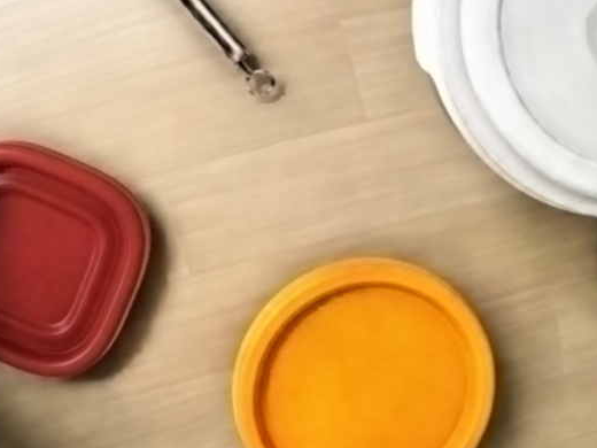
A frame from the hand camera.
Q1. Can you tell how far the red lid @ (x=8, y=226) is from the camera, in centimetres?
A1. 21.5 cm.

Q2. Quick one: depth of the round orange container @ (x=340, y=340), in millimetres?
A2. 209 mm.

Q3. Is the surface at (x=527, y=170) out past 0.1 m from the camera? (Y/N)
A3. Y.

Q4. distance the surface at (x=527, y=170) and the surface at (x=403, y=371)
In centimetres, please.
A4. 7.3 cm.

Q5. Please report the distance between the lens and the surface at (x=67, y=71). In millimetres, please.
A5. 218 mm.

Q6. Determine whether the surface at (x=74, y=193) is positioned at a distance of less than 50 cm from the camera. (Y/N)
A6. Y.

